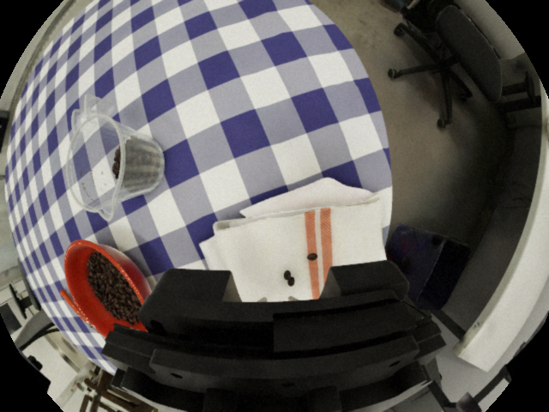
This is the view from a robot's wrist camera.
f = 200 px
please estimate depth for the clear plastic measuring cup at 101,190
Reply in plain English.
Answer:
The camera sees the clear plastic measuring cup at 101,190 at a depth of 0.156 m.
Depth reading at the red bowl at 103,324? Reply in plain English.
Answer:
The estimated depth of the red bowl at 103,324 from the camera is 0.188 m.
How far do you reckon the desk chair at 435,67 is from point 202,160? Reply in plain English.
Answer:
Between the desk chair at 435,67 and point 202,160, the distance is 1.304 m.
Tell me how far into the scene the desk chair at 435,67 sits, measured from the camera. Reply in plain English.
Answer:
From where the picture was taken, the desk chair at 435,67 is about 0.684 m away.
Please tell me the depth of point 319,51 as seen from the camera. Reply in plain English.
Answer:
Point 319,51 has a depth from the camera of 0.185 m.
